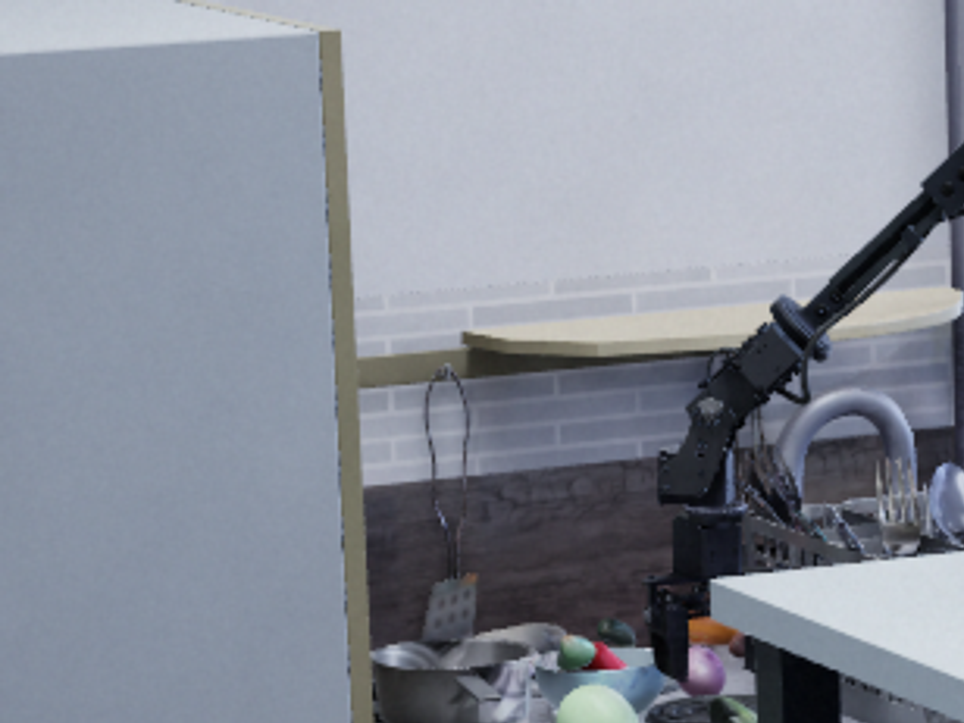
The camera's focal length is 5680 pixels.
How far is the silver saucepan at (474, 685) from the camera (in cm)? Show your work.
Real span: about 10.1 cm
Endpoints: (375, 685), (531, 685)
Apparent span = 531 - 375 = 156 px
Distance from the camera = focal length * real span / apparent span = 5680 * 10.1 / 156 = 367.7 cm
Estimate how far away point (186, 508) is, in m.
3.433
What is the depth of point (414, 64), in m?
3.871
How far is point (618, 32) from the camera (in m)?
3.933
